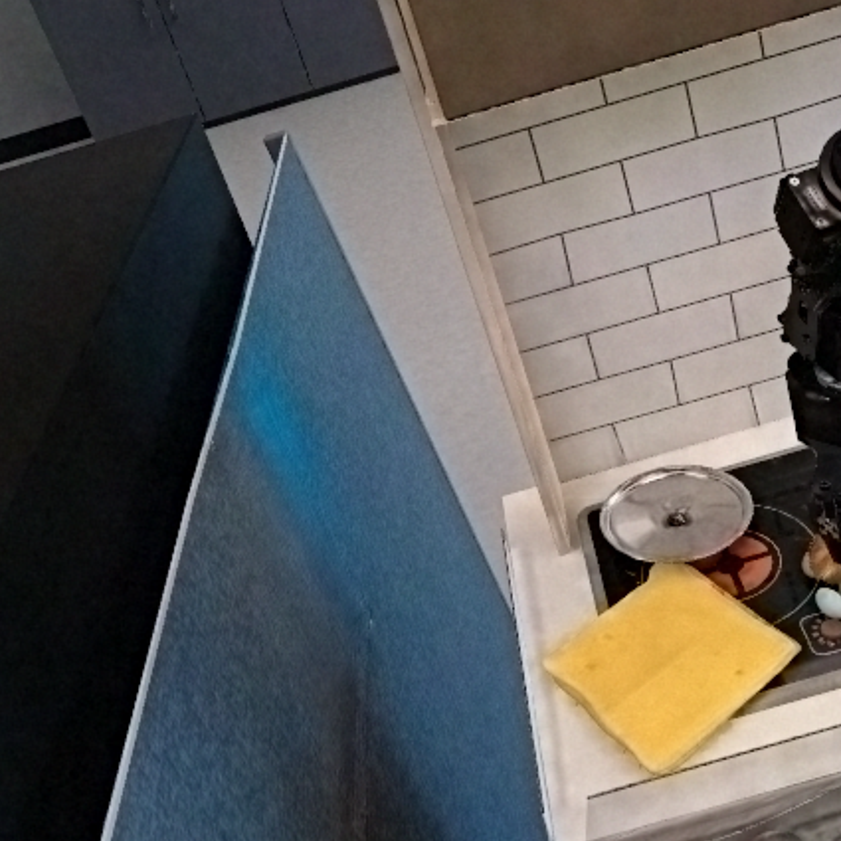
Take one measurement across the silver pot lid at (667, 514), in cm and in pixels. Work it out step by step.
Real size ≈ 9.5 cm
Edges: (599, 514), (751, 514)
Apparent size = 751 - 599 = 152 px
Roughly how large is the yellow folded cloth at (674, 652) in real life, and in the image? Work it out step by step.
Real size ≈ 10.8 cm
Edges: (598, 726), (732, 597)
Apparent size = √((732 - 598)² + (726 - 597)²) = 186 px
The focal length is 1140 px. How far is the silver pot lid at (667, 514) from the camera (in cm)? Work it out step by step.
Depth = focal length × real size / apparent size = 1140 × 9.5 / 152 = 71.2 cm
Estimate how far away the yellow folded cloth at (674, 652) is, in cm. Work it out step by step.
Depth = focal length × real size / apparent size = 1140 × 10.8 / 186 = 66.2 cm
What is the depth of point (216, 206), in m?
1.08
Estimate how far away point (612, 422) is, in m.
0.79
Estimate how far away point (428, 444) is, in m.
1.47
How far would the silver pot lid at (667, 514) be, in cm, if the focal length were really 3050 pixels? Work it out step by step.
Depth = focal length × real size / apparent size = 3050 × 9.5 / 152 = 190.6 cm
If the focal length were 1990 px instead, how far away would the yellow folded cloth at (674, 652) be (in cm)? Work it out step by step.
Depth = focal length × real size / apparent size = 1990 × 10.8 / 186 = 115.5 cm
